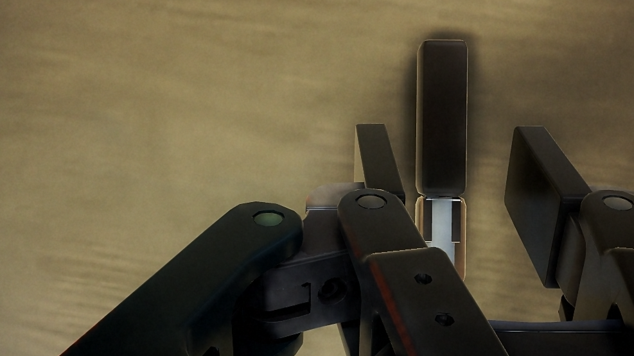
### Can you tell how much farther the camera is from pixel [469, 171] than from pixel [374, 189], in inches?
roughly 2.6 inches

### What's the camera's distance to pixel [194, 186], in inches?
roughly 7.7 inches

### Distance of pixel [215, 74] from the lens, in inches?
roughly 7.7 inches

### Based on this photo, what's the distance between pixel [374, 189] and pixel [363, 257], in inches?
roughly 0.9 inches

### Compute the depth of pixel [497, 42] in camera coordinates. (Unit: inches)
roughly 7.6 inches

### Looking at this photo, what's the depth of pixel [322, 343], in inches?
roughly 7.7 inches

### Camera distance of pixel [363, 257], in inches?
roughly 4.3 inches

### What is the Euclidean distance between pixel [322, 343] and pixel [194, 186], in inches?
roughly 2.2 inches

